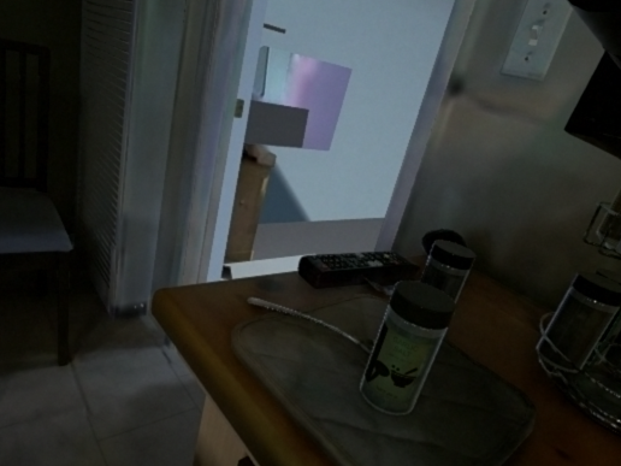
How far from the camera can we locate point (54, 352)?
150.0 cm

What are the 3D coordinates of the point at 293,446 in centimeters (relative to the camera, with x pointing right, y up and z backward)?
(-1.2, -13.9, -27.9)

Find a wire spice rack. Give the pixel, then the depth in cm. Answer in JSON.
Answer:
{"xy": [614, 401], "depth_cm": 41.3}

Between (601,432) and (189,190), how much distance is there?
1273mm

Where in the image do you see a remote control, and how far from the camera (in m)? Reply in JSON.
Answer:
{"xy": [342, 271], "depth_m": 0.500}

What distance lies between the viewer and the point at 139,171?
1.549 metres

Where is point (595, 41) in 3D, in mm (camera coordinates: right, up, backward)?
(357, 239, -566)

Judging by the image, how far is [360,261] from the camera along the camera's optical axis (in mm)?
533

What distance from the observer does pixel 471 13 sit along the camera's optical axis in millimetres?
687

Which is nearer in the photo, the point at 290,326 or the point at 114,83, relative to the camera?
the point at 290,326

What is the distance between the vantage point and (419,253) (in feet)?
2.556

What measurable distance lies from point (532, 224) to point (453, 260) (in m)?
0.263

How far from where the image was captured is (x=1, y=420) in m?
1.208

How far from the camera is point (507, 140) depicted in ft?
2.144

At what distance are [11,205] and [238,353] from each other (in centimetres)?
137.6

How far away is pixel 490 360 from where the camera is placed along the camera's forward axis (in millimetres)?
444

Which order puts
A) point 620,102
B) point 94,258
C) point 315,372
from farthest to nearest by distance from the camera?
point 94,258, point 315,372, point 620,102

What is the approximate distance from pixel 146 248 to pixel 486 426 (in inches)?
61.89

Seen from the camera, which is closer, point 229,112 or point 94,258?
point 229,112
